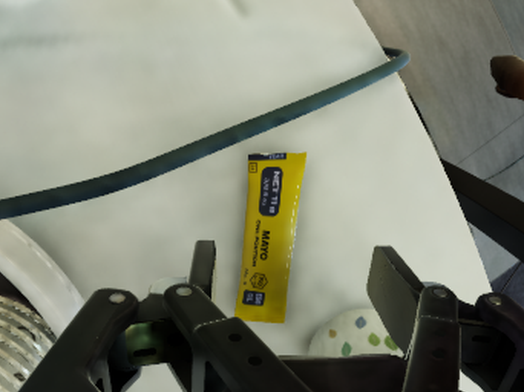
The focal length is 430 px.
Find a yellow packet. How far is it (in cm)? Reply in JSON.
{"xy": [258, 296], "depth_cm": 23.0}
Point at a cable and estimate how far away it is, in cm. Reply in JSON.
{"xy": [227, 135], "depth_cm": 14.1}
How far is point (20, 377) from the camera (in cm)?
17.6
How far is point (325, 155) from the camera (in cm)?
21.5
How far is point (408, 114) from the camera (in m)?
0.208
